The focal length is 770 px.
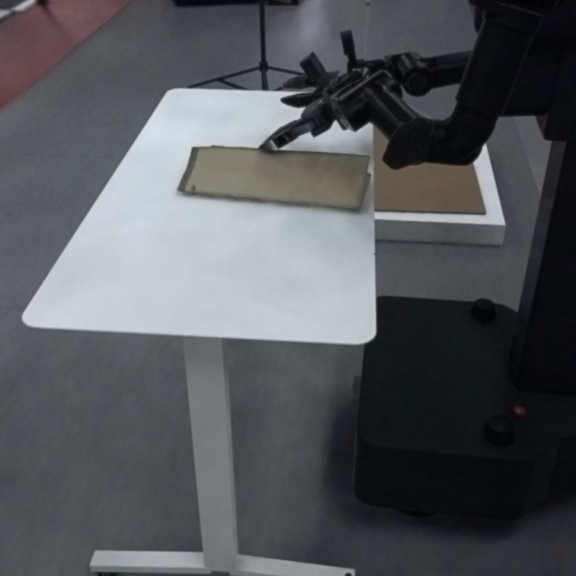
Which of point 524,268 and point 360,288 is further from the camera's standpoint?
point 524,268

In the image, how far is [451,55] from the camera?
1816 mm

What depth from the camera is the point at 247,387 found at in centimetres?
235.0

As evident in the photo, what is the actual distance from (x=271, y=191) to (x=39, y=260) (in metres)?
1.622

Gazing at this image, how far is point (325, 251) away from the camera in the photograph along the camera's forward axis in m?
1.484

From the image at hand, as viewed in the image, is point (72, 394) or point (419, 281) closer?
point (72, 394)

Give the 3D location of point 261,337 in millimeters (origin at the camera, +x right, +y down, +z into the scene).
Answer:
(-43, 81, 1257)

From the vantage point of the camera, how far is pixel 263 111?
2.115 metres

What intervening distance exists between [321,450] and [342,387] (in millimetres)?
268

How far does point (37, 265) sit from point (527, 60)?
2.111 m

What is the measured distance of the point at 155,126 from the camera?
6.636 feet

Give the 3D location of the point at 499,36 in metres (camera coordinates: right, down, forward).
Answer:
(0.336, -0.399, 1.214)

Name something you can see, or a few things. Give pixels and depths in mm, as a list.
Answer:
- white box (410, 231): 3040 mm

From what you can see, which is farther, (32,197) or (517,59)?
(32,197)

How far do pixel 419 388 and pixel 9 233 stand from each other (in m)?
2.021

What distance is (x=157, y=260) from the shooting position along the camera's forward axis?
1.457 m

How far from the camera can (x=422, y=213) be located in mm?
3064

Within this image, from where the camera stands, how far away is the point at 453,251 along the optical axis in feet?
9.834
